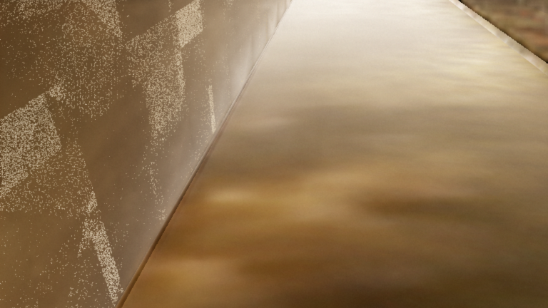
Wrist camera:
**Distance of point x=472, y=264 from the lens? Use cm. No need to be exact. Answer in JSON.**
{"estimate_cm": 10}

**Distance of point x=153, y=116 from the lens? Use cm. No need to be exact. Answer in JSON.**
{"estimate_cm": 10}

**Distance of point x=469, y=126 from the lens? Use cm. No need to be exact. Answer in JSON.**
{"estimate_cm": 16}

**Distance of point x=481, y=70 from the lens? Use cm. No need to be exact. Answer in JSON.**
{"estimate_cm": 22}

**Distance of point x=409, y=257 from the lens? Use cm. No need to be exact. Answer in JSON.**
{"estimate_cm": 10}

**Distance of point x=310, y=174 from the lens? Use cm. No need to be exact. Answer in JSON.**
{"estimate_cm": 13}

**From this vantage point, how far off is point x=262, y=304? Use cm. No need to be exact. Answer in JSON.**
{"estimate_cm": 9}

